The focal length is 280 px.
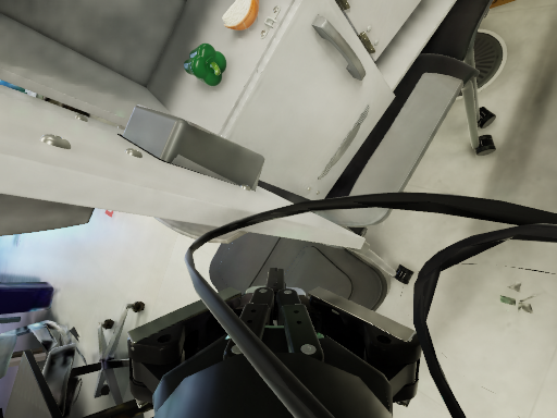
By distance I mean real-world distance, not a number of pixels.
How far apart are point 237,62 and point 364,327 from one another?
36.3 cm

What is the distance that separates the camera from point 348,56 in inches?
14.79

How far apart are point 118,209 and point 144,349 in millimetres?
63

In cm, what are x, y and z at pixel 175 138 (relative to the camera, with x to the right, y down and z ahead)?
(-6.4, -4.4, 17.7)

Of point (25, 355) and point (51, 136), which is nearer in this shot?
point (51, 136)

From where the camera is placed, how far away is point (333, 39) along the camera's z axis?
1.162 feet

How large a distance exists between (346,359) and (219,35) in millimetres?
454

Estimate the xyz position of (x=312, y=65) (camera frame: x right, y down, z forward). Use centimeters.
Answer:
(4.7, -19.7, 38.9)

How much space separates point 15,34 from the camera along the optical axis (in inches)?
13.29

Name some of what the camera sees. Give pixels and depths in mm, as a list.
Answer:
- green pepper [206, 56]: 361 mm

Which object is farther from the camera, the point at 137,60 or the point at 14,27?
the point at 137,60

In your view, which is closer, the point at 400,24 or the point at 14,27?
the point at 14,27

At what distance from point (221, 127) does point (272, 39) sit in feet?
0.406

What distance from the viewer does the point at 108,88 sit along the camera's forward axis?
36.6 cm

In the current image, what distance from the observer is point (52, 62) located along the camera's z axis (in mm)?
323

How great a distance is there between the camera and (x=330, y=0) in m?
0.349

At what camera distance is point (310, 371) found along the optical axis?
0.225 feet

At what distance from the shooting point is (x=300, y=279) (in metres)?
0.835
